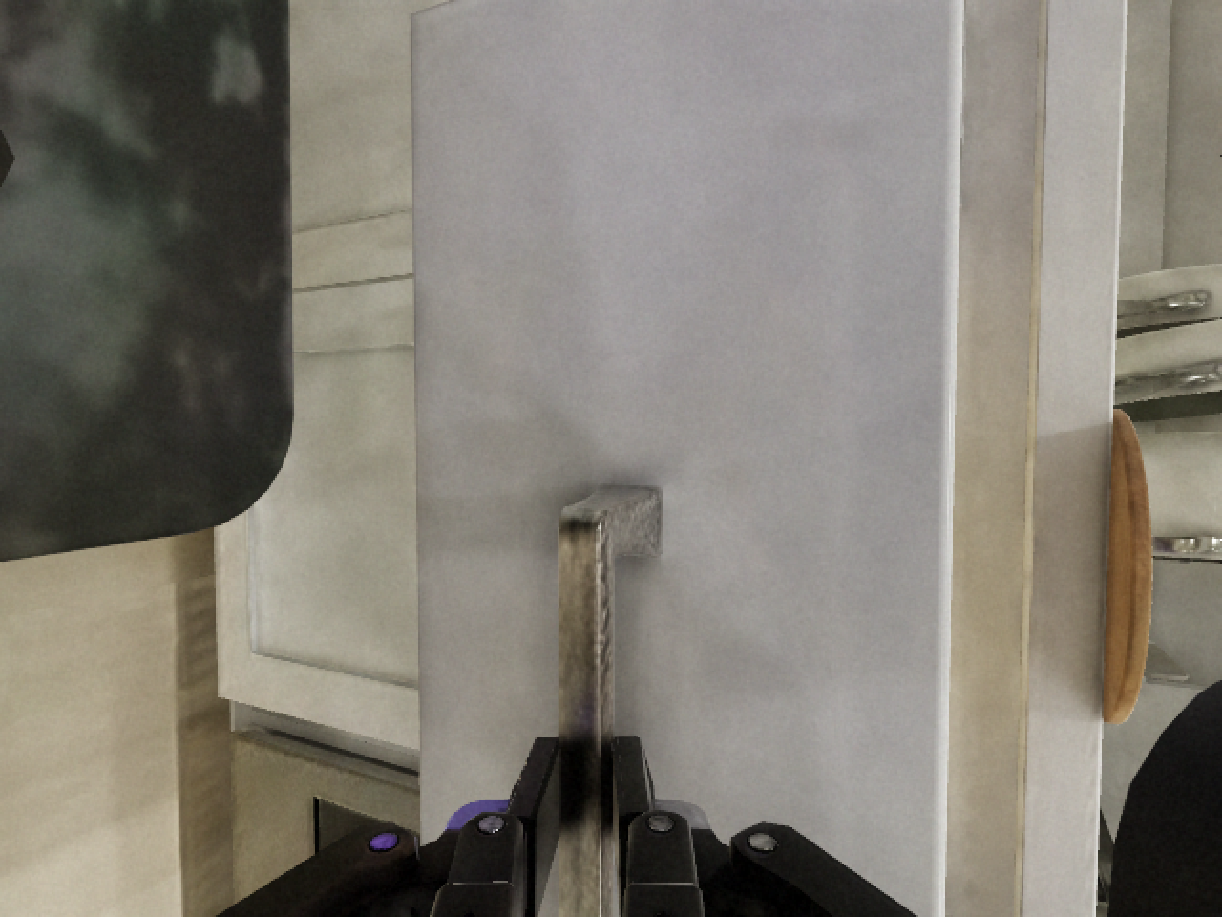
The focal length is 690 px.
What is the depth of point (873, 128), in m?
0.159
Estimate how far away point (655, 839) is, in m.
0.126
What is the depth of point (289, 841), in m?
0.723
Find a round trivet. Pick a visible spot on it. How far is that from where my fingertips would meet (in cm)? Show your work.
Where the fingertips would meet: at (586, 773), depth: about 17.4 cm
Round trivet: at (1127, 486), depth: about 34.9 cm
Ahead = object depth - fingertip depth = 34.9 - 17.4 = 17.5 cm
Right of the fingertips: about 26.8 cm
Down from the fingertips: about -6.6 cm
Distance = sqrt(ahead^2 + right^2 + down^2) = sqrt(17.5^2 + 26.8^2 + (-6.6)^2) = 32.7 cm
